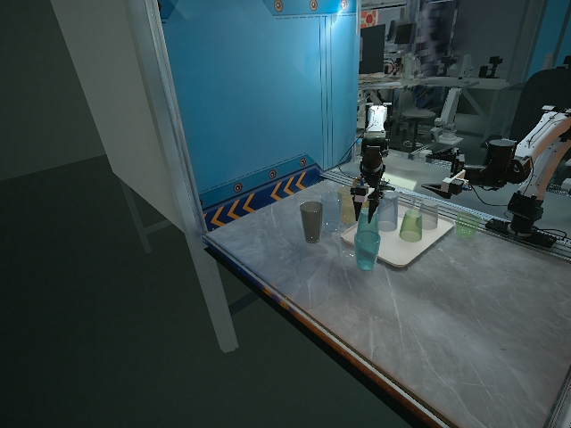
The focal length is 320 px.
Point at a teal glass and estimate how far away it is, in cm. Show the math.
Position in the image: (368, 252)
Edge pixels: (367, 230), (367, 270)
Size in pixels = 270 - 230 = 40 px
Actual size ~ 12.9 cm
Distance from the camera = focal length * actual size / size in pixels = 320 * 12.9 / 40 = 103.2 cm
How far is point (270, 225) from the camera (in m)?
1.305
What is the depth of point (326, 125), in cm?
164.2
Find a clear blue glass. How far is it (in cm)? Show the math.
Position in the image: (330, 210)
Edge pixels: (331, 191), (331, 231)
Size in pixels = 231 - 191 = 40 px
Actual size ~ 15.2 cm
Distance from the camera = focal length * actual size / size in pixels = 320 * 15.2 / 40 = 121.6 cm
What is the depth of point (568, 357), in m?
0.716
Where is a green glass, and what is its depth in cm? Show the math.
Position in the image: (467, 231)
Edge pixels: (467, 239), (469, 211)
Size in pixels = sqrt((469 - 467)**2 + (239 - 211)**2) = 28 px
Actual size ~ 10.3 cm
Distance from the camera = focal length * actual size / size in pixels = 320 * 10.3 / 28 = 117.7 cm
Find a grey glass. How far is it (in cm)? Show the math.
Position in the image: (311, 228)
Edge pixels: (311, 200), (311, 243)
Size in pixels = 243 - 200 = 43 px
Actual size ~ 15.5 cm
Distance from the camera = focal length * actual size / size in pixels = 320 * 15.5 / 43 = 115.3 cm
